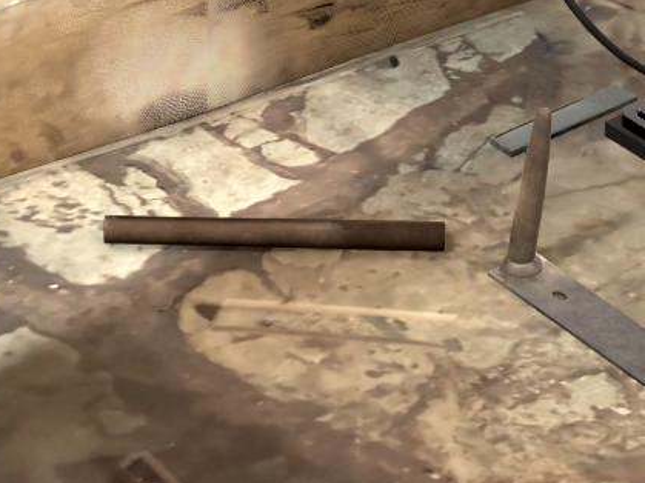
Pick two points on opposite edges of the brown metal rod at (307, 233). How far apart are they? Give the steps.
True size ≈ 24.8 cm
Endpoints: (103, 230), (444, 236)
Apparent size = √((444 - 103)² + (236 - 230)²) = 341 px
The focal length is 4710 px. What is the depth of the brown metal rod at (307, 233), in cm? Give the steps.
Depth = focal length × true size / apparent size = 4710 × 24.8 / 341 = 342.5 cm
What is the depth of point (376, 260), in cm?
341.6
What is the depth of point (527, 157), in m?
3.346
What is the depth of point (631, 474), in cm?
319.7
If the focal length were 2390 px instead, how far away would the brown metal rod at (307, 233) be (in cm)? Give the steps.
Depth = focal length × true size / apparent size = 2390 × 24.8 / 341 = 173.8 cm
